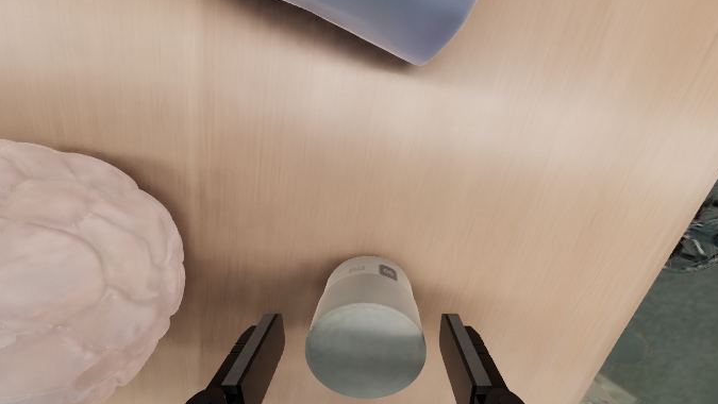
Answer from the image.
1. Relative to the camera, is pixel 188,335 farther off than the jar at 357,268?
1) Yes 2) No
1
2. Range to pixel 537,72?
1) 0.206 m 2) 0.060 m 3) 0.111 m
3
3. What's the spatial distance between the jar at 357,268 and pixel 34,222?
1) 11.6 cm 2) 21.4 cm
1
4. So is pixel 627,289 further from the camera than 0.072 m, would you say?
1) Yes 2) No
1
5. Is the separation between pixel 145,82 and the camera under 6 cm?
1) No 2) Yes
1
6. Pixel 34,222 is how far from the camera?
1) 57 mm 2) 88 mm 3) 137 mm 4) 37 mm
2
